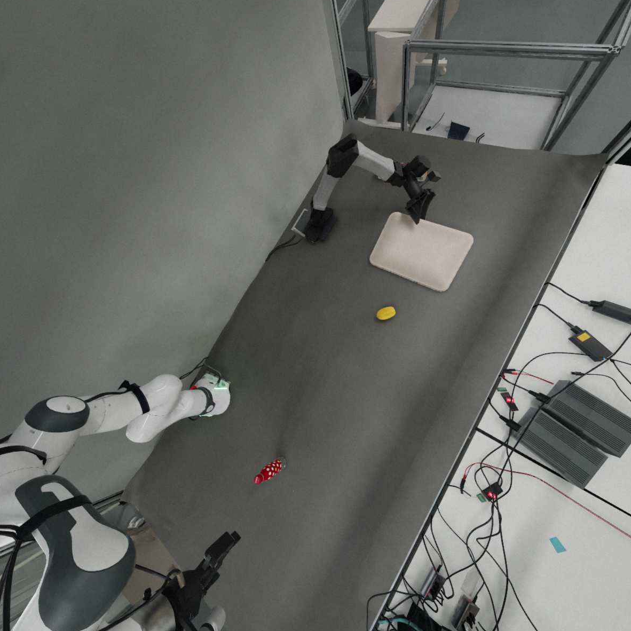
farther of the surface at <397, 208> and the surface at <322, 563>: The surface at <397, 208>
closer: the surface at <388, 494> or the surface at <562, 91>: The surface at <388, 494>
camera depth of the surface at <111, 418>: 28.4 inches
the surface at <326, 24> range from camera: 38.6 inches
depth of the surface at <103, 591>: 12.5 inches
